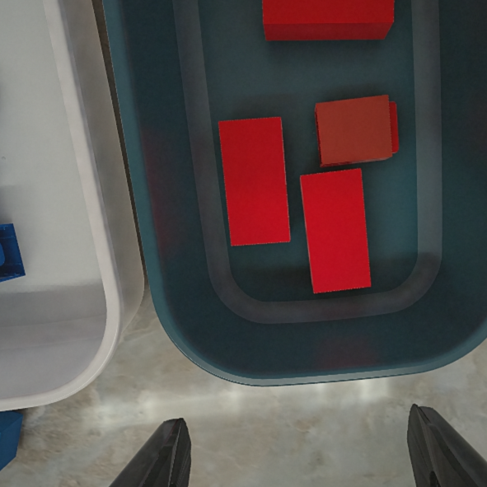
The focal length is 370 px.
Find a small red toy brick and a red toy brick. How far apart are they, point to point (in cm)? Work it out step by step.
Small red toy brick: pixel (367, 130), depth ≈ 19.9 cm
Red toy brick: pixel (264, 179), depth ≈ 19.5 cm
Gap in the image plane ≈ 6.2 cm
Depth gap = 19.9 - 19.5 = 0.4 cm
Distance = √(gap in the image plane² + depth gap²) = √(6.2² + 0.4²) = 6.2 cm
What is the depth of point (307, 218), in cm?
19.9
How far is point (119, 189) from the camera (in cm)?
19.4
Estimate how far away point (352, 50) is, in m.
0.206
